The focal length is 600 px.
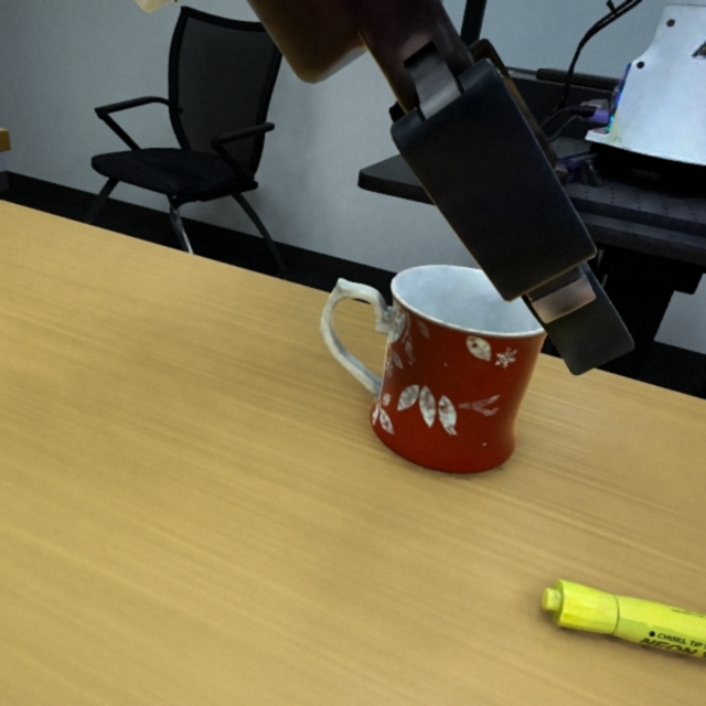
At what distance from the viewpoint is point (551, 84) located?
112.8cm

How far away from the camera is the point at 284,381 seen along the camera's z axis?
404 millimetres

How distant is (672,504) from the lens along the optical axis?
0.342 meters

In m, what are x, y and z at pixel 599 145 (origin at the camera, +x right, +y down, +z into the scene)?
(0.293, -0.247, 0.708)

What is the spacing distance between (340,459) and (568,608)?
141 mm

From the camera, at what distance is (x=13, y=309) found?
1.455ft

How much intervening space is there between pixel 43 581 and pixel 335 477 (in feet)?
0.477

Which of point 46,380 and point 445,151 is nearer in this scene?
point 445,151

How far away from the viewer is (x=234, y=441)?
342 mm

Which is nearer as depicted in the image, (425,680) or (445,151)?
(445,151)

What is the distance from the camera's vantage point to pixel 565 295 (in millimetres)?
174

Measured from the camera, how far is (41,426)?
1.091 feet

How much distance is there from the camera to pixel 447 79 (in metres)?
0.142

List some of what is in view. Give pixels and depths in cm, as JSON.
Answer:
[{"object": "yellow marker", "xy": [683, 639], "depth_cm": 24.7}, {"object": "black chair", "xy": [218, 146], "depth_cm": 181.4}]

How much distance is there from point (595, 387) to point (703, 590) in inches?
7.30

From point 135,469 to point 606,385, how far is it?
0.341m

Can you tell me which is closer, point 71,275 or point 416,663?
point 416,663

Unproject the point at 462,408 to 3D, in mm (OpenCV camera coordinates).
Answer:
(59, 30, 320)
